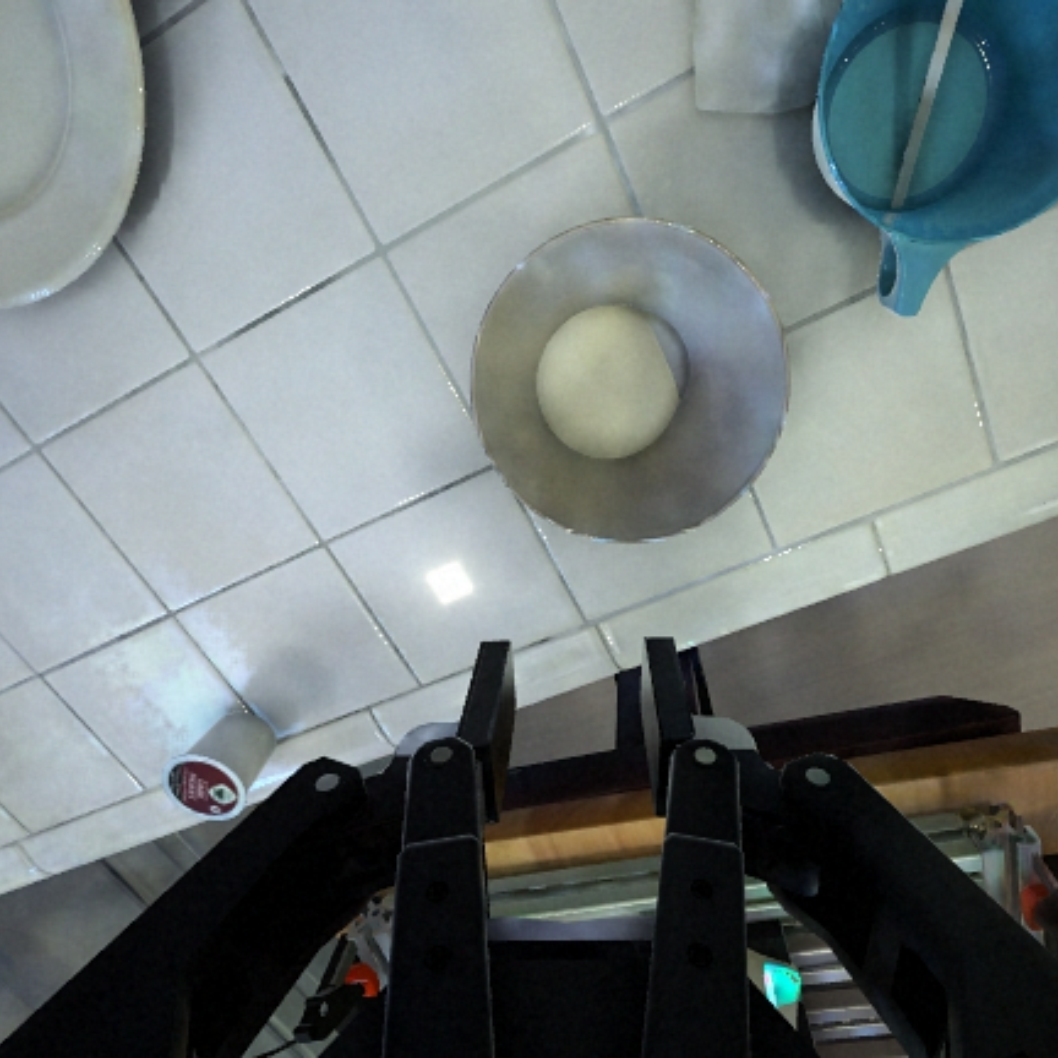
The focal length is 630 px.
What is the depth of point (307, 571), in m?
0.359
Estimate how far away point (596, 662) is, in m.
0.367
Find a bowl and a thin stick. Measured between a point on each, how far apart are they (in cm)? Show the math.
Bowl: pixel (662, 488), depth: about 29.0 cm
Thin stick: pixel (949, 18), depth: about 20.6 cm
Gap in the image plane: about 16.9 cm
Depth gap = 29.0 - 20.6 = 8.4 cm
Distance = sqrt(gap in the image plane^2 + depth gap^2) = sqrt(16.9^2 + 8.4^2) = 18.9 cm
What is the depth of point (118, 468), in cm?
34.2
